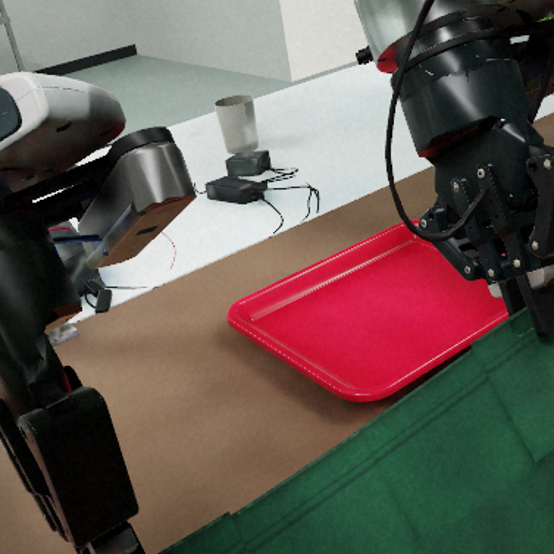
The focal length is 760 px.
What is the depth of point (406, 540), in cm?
39.7
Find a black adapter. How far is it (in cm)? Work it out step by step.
Pixel: (252, 162)
Edges: (226, 165), (270, 162)
Size in the image = √((270 − 226)² + (165 − 162)²) = 44 px
Real size ≈ 8.1 cm
Distance from the camera = focal length × real size ÷ size in the image = 760 × 8.1 ÷ 44 = 139.9 cm
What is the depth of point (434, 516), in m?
0.406
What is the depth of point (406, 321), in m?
0.873
